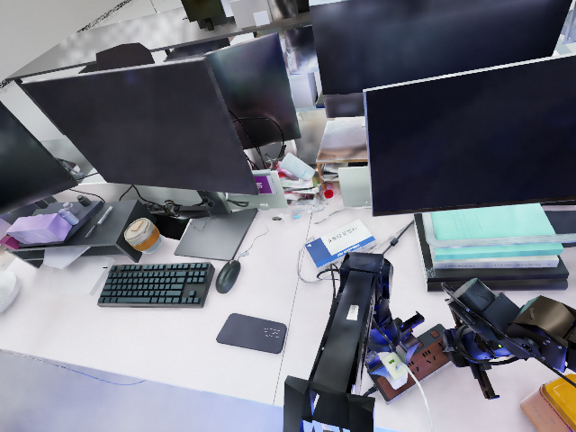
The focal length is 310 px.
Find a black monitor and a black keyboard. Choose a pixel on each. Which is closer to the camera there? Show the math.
Black monitor: pixel (430, 170), depth ≈ 61.3 cm
Black keyboard: pixel (150, 292), depth ≈ 92.6 cm
Compare the depths: 61.3 < 92.6
Closer: black monitor
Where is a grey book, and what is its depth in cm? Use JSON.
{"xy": [512, 261], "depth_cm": 69.2}
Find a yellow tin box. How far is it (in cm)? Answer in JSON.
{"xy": [539, 407], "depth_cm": 51.7}
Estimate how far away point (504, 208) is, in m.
0.75
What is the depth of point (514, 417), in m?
0.57
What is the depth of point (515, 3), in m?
0.68
